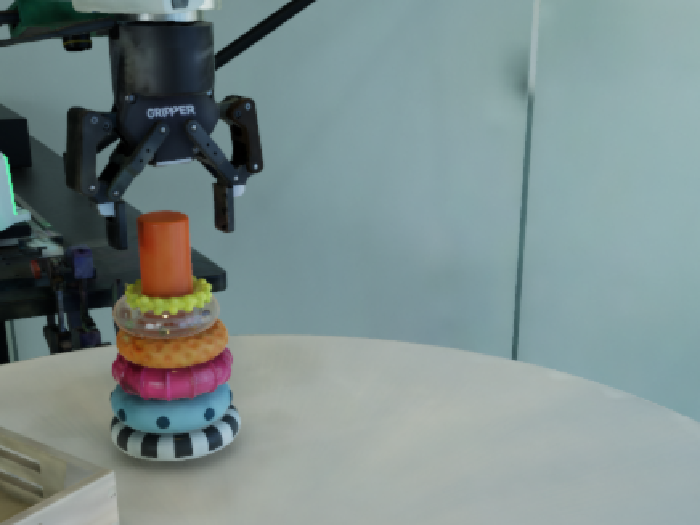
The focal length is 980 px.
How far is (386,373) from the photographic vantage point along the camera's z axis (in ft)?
3.16

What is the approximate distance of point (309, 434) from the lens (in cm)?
83.5

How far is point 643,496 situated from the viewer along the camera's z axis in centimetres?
73.4

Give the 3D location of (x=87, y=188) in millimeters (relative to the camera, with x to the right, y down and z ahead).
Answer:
(-186, -51, 708)

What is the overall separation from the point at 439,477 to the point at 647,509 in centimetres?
16.1

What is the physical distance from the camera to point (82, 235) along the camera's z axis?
138.5cm

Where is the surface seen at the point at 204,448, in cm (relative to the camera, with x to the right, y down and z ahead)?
(-11.6, 14.9, 77.8)

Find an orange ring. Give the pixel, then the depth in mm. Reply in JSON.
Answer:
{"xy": [174, 349], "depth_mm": 756}

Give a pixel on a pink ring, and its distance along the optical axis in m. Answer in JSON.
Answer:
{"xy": [138, 382], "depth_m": 0.763}

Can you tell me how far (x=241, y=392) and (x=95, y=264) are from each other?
16.32 inches

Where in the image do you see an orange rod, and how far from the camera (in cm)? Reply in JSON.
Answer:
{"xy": [169, 236], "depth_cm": 75.5}

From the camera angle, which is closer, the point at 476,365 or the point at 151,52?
the point at 151,52

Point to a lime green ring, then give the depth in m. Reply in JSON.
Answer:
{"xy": [135, 296], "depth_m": 0.764}

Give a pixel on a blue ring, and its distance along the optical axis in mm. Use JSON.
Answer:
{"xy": [169, 413], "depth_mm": 765}

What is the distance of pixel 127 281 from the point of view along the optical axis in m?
1.18

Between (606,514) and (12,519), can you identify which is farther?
(606,514)

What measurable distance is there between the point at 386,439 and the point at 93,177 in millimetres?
321

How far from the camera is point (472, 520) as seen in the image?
701mm

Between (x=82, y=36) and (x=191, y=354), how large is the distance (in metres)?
0.25

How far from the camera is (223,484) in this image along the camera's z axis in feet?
2.47

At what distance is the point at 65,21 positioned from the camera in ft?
2.43
